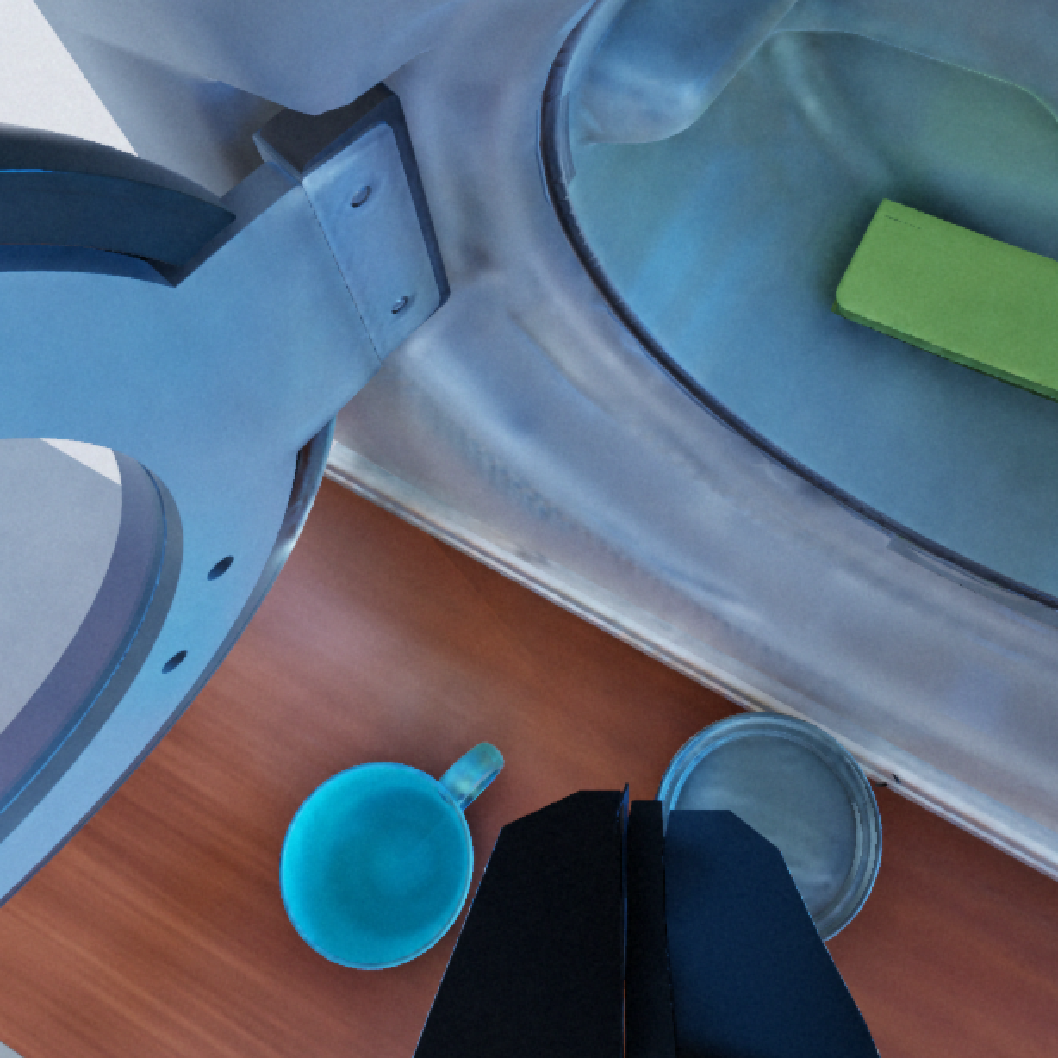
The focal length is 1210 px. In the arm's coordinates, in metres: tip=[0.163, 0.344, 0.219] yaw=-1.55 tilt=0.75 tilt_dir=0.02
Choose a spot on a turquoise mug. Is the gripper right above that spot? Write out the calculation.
Turquoise mug: pixel (407, 867)
Spot straight below the gripper: (611, 855)
Error right in the picture ≈ -0.066 m
Error up in the picture ≈ -0.004 m
Picture right, in the arm's axes = (cos(yaw), sin(yaw)) = (cos(-1.55), sin(-1.55)) = (0.021, -1.000)
Picture up, in the arm's axes = (-sin(yaw), cos(yaw)) = (1.000, 0.021)
Move = error right × picture right + error up × picture up = -0.066 × (0.021, -1.000) + (-0.004) × (1.000, 0.021) = (-0.005, 0.066) m
Goal = tip + move = (0.163, 0.344) + (-0.005, 0.066) = (0.158, 0.410) m
Length of the move = √((-0.005)² + 0.066²) = 0.066 m
Lined up (within 0.02 m)? 0.066 ≥ 0.02, so no
